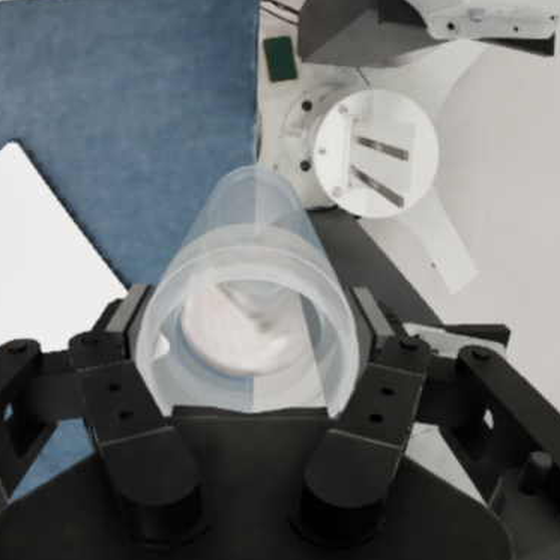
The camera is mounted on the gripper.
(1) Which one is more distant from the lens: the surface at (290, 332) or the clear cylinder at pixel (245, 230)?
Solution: surface at (290, 332)
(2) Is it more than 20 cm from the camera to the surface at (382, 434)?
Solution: nope
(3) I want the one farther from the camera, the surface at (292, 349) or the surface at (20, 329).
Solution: surface at (20, 329)
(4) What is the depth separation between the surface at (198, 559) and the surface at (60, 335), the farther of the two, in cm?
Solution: 43.4
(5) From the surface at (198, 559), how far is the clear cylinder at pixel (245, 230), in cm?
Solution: 9.8
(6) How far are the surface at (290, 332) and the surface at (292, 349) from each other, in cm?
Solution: 1.3
